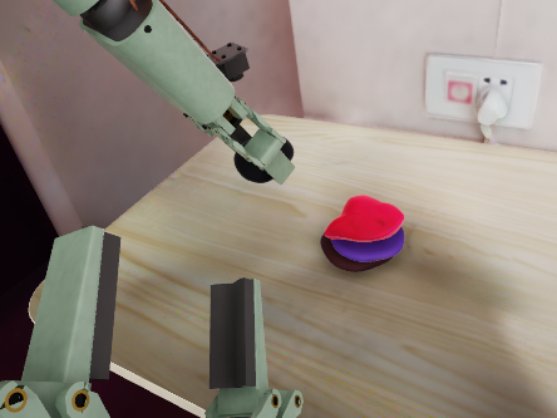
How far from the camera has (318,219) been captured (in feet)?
1.70

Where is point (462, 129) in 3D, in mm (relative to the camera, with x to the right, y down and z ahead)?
(222, -95, 596)

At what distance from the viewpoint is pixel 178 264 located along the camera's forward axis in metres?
0.50

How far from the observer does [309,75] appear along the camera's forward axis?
670mm

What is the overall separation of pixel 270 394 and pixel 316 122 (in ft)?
1.66

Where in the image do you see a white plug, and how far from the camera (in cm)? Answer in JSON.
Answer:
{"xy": [493, 103], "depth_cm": 52.9}

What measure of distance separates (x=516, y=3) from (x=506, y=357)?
13.64 inches

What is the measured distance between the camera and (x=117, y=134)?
1235 millimetres

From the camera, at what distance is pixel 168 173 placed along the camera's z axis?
1204 millimetres

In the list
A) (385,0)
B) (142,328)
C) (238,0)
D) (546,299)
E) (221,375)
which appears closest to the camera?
(221,375)

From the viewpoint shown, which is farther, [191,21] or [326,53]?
[191,21]

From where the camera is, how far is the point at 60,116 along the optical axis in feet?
4.41

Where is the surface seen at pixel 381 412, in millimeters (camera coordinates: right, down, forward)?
(72, 140, 342)

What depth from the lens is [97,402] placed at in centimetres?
15.2

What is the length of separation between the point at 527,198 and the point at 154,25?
385mm

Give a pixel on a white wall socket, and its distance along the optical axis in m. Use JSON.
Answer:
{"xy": [461, 93], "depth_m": 0.563}

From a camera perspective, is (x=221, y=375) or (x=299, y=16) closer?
(x=221, y=375)

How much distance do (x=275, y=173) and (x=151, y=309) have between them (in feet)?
0.55

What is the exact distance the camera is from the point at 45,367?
158mm
